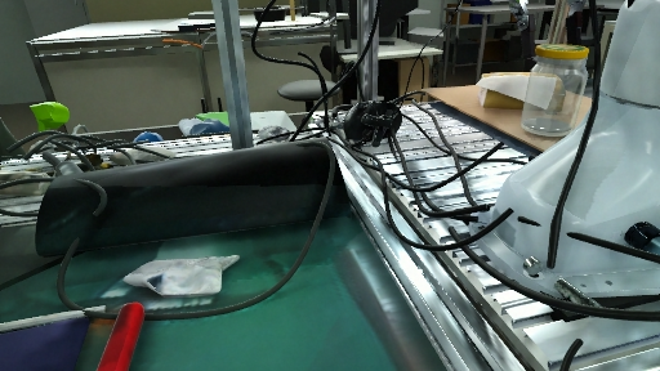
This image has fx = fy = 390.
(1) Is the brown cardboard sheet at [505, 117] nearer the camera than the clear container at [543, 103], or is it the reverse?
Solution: clear container
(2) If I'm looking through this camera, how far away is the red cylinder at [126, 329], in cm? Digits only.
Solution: 33.7
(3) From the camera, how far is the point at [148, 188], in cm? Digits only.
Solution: 45.1
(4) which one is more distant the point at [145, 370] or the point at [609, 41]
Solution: point at [609, 41]
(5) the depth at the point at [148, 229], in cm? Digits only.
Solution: 42.6
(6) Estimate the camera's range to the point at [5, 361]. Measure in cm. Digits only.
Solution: 32.5
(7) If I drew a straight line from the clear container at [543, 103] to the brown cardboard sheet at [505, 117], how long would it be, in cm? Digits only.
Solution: 10.9
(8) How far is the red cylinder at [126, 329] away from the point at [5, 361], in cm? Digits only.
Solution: 9.8
